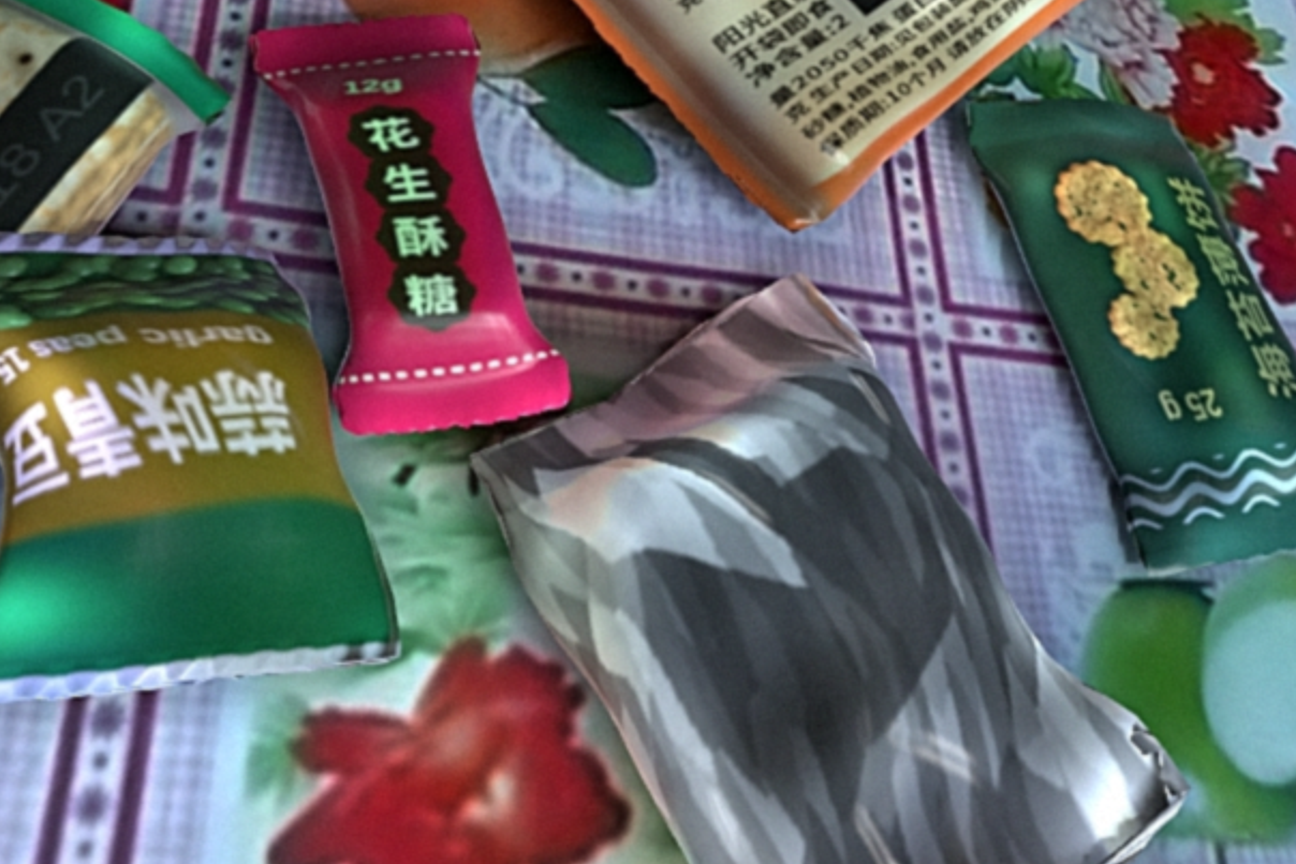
Prompt: So how long's the dark green pack at pixel (1206, 365), in centimeters? Just the number.
Response: 9.7

Prompt: Out of the green pea snack pouch at pixel (174, 483) and the dark green pack at pixel (1206, 365), which is closer in?
Response: green pea snack pouch

Prompt: If I'm looking through this camera, how far away is the silver foil pack at pixel (810, 644), in centimeters? Just the number.
Response: 15.2

Prompt: For this image, determine the depth of the pink-red candy pack at pixel (458, 296). I need it in centimeters. Just the number.
Response: 16.7

